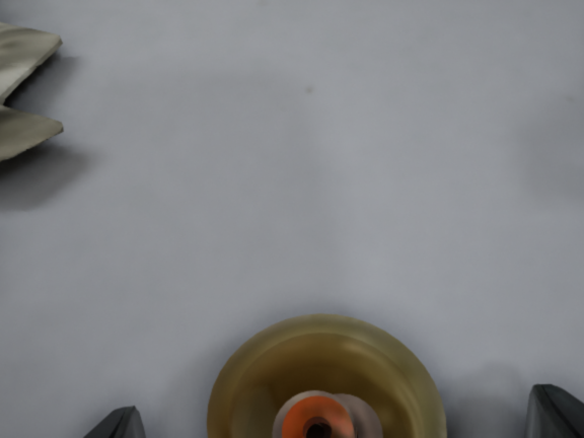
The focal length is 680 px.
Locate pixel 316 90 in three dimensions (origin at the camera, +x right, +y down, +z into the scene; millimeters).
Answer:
(5, -26, 139)

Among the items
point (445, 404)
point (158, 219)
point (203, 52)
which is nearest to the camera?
point (445, 404)

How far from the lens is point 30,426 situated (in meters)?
0.107

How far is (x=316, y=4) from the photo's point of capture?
15.1 centimetres

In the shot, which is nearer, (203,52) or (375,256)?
(375,256)

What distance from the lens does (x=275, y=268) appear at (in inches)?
4.67

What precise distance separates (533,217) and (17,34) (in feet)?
0.351

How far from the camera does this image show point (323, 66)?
142 millimetres

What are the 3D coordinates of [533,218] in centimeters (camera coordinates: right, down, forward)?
(4.3, 0.0, 12.1)

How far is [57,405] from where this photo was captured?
10.9 centimetres

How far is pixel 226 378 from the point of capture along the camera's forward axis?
91mm

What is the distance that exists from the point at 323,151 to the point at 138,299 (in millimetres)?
44

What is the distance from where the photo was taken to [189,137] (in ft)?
0.441

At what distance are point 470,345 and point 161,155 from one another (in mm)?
67

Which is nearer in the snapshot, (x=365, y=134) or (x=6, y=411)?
(x=6, y=411)

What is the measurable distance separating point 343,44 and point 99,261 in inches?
2.65

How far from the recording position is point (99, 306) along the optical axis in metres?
0.117

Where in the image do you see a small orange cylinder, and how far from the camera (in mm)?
(313, 413), 89 mm
